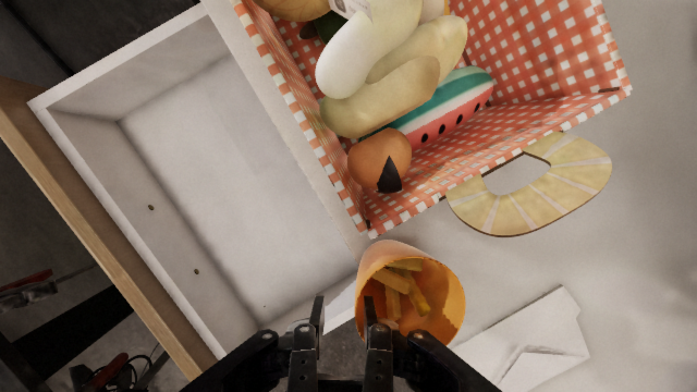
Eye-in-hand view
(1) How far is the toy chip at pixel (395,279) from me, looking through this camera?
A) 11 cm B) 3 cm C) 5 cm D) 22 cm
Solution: D
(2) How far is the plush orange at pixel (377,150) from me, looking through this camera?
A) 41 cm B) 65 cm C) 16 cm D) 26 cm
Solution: C
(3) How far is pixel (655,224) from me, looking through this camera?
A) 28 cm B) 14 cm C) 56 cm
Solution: A
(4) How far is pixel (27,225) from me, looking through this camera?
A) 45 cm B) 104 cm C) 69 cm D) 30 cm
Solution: B
